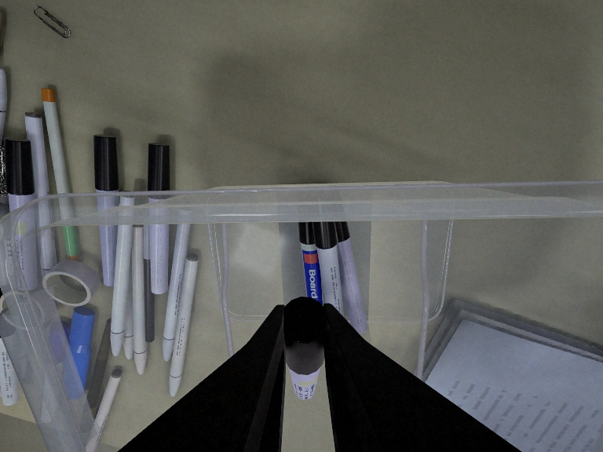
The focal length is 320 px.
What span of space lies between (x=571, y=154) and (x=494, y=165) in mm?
57

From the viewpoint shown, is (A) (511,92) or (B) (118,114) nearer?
(A) (511,92)

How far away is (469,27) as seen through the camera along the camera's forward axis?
0.22 metres

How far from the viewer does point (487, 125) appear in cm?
24.4

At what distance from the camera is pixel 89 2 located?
0.24 metres

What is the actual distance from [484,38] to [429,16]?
1.64 inches

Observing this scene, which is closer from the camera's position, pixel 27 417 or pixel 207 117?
pixel 207 117

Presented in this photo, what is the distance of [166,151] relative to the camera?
0.840 feet

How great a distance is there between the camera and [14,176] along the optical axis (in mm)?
256

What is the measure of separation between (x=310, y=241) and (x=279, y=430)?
17.4 centimetres

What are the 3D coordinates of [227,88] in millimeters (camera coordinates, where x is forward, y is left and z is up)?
(248, 58, 108)

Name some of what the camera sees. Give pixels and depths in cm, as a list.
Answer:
- pale lavender pen (35,133): 26.0 cm
- orange tipped pen (50,103): 25.4 cm
- lavender marker (345,262): 26.6 cm

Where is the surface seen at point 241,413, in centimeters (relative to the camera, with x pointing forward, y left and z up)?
(5.3, 1.0, -3.1)

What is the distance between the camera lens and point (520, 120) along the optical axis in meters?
0.24

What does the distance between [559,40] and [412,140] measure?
0.380ft

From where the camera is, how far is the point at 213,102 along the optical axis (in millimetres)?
252

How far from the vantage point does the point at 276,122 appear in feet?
0.83
